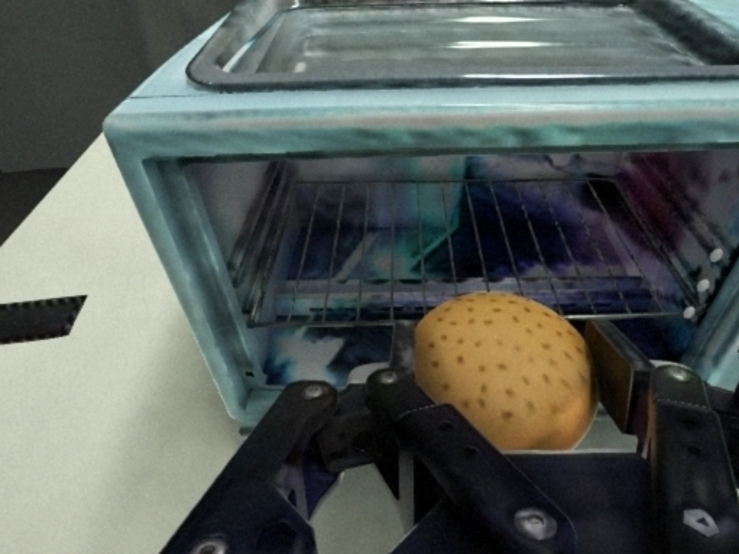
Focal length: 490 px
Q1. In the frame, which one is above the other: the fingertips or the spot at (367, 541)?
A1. The fingertips

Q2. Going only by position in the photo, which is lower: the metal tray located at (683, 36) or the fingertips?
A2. The fingertips

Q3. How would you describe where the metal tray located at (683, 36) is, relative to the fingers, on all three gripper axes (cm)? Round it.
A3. Right 10cm, up 11cm and forward 11cm

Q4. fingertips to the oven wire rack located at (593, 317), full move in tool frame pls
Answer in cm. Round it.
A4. Right 6cm, down 2cm and forward 7cm

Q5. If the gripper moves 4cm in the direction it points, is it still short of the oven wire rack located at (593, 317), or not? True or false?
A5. True

